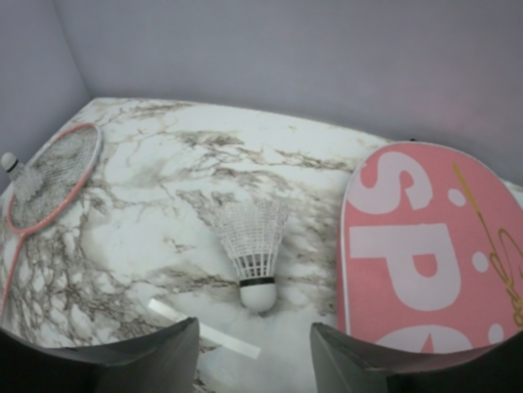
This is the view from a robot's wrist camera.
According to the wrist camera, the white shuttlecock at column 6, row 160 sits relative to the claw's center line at 45mm up.
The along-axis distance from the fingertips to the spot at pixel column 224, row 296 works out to 70mm.
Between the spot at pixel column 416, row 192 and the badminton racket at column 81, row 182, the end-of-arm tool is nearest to the spot at pixel column 416, row 192.
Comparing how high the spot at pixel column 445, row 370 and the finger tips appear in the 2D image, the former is lower.
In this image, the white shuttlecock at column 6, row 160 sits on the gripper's left.
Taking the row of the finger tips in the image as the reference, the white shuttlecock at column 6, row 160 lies above it.
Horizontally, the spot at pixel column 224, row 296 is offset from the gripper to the left.
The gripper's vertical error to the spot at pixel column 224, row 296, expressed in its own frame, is 62mm down.
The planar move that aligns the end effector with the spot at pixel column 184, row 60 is 112mm left and 140mm up.
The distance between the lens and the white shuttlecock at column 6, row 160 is 225mm.
